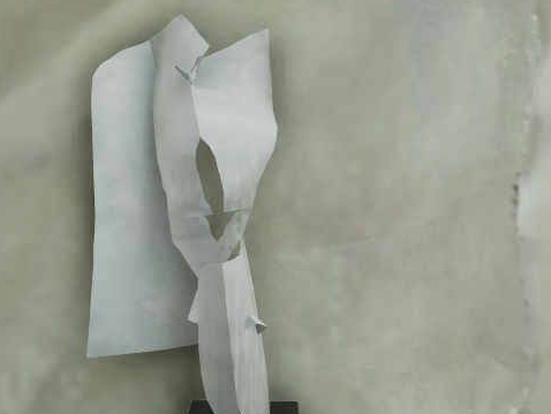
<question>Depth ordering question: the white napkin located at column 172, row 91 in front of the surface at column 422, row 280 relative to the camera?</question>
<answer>yes</answer>
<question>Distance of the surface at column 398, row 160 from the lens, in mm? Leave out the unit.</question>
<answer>193</answer>
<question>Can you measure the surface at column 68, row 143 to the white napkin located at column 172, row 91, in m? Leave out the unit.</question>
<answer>0.044</answer>
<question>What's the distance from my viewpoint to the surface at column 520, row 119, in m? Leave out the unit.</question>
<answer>0.205</answer>
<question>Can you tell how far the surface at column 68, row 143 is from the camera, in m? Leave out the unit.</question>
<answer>0.200</answer>
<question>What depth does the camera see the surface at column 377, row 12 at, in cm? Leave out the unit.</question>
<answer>19.0</answer>
